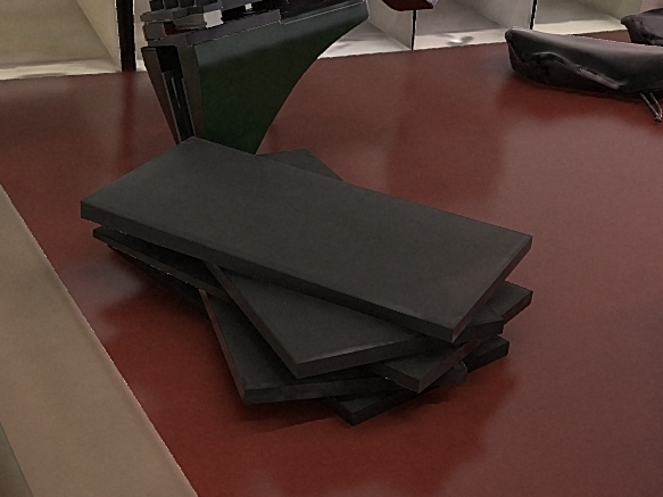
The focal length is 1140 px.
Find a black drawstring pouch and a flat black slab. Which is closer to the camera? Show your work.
Black drawstring pouch: at (580, 57), depth ≈ 77.4 cm
Flat black slab: at (213, 210), depth ≈ 48.5 cm
Compare the depths: 48.5 < 77.4
Closer: flat black slab
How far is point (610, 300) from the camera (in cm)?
52.0
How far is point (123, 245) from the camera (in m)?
0.503
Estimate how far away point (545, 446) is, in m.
0.421
